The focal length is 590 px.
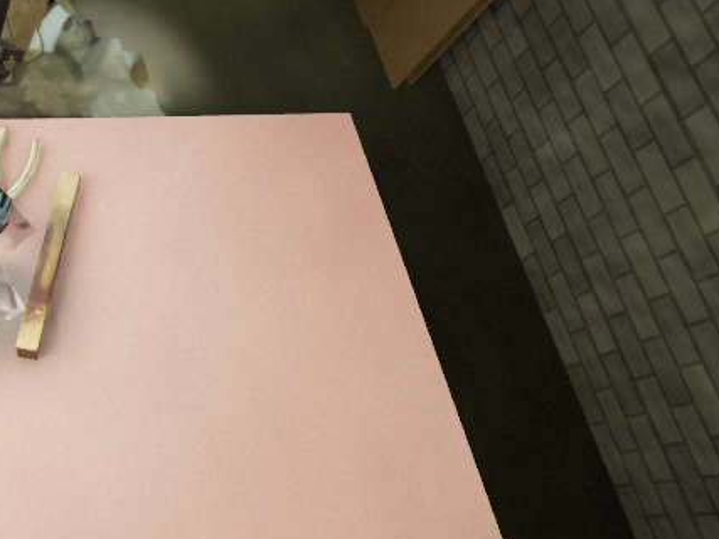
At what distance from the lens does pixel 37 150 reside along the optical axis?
0.77 m

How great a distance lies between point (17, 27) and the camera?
190.7 centimetres

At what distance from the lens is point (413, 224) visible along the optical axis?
247.2cm

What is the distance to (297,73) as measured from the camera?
8.283 ft

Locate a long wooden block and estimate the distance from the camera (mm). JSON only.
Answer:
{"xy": [59, 229], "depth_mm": 712}

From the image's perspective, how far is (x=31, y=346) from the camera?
0.63m

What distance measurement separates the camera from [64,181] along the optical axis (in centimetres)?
74.3

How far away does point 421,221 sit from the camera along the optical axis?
2501 mm

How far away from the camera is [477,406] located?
2.24 meters
